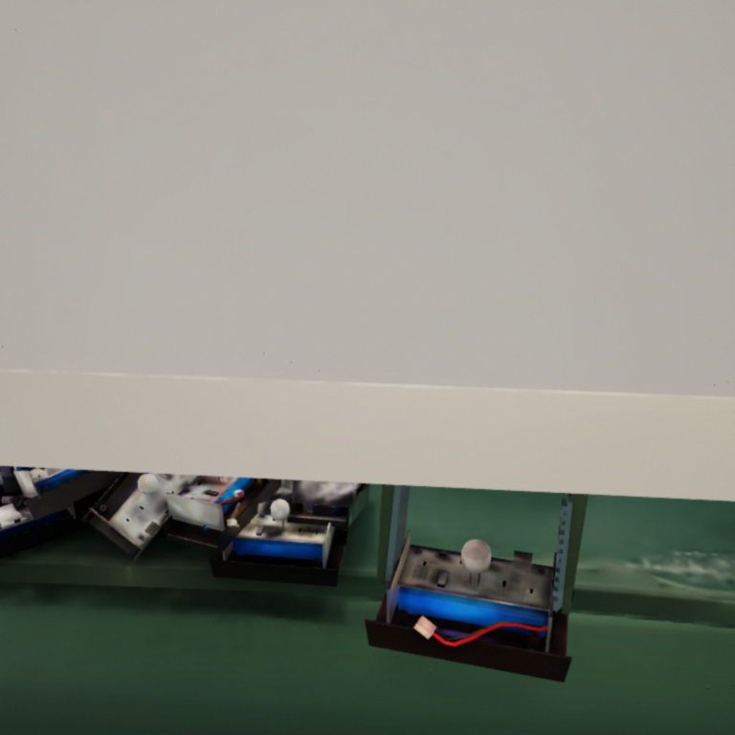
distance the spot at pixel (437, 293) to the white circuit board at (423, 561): 0.20 m
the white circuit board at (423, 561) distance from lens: 0.38 m
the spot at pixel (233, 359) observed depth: 0.22 m
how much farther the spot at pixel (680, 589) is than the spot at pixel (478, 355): 0.33 m
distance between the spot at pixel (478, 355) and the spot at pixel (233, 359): 0.06 m
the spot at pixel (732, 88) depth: 0.18 m
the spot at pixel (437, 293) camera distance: 0.20 m
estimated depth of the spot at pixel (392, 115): 0.19 m
